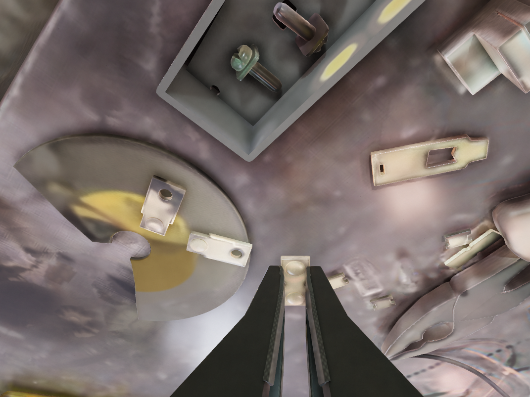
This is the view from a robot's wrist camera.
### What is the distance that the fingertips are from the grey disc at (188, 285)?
about 6.6 cm

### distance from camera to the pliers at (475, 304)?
about 17.1 cm

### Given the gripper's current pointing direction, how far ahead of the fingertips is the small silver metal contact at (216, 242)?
about 2.6 cm

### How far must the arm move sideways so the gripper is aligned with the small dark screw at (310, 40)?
0.4 cm right

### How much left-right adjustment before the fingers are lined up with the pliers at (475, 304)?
7.8 cm right

